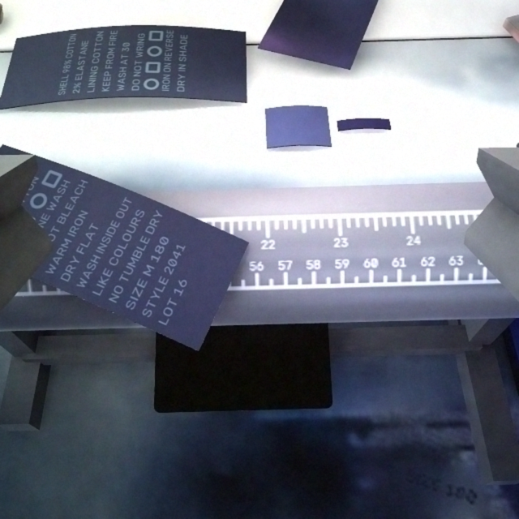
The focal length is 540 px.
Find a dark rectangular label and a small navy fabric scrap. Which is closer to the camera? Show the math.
Dark rectangular label: at (99, 227), depth ~ 17.9 cm
Small navy fabric scrap: at (304, 119), depth ~ 20.3 cm
Comparison: 17.9 < 20.3
Closer to the camera: dark rectangular label
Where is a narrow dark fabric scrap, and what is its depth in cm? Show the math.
Location: (361, 122)
Edges: (337, 124), (389, 123)
Size in the image = sqrt((389 - 337)**2 + (124 - 123)**2) = 52 px
True size ~ 2.0 cm
Distance from the camera = focal length * true size / size in the image = 540 * 2.0 / 52 = 20.8 cm
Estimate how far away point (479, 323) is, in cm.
83.2
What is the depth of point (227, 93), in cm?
21.1
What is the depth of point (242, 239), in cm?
18.2
